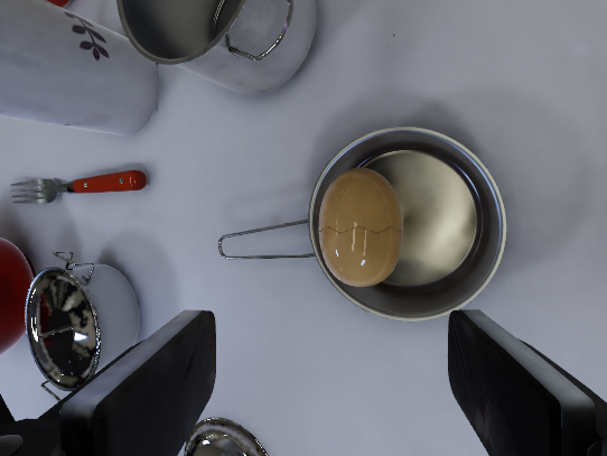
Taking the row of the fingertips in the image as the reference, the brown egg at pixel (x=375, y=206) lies above it.
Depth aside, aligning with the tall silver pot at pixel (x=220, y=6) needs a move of 8.3 centimeters left and 17.6 centimeters up.
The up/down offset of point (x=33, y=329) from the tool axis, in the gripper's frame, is 8.2 centimeters down.
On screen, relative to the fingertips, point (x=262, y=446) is lower.
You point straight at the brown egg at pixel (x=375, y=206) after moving 2.1 centimeters right and 3.2 centimeters up.
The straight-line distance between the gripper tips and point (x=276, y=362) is 16.0 centimeters.
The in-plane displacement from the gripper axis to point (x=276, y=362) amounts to 4.0 centimeters left and 8.3 centimeters down.
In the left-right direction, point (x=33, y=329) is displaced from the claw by 26.1 centimeters left.
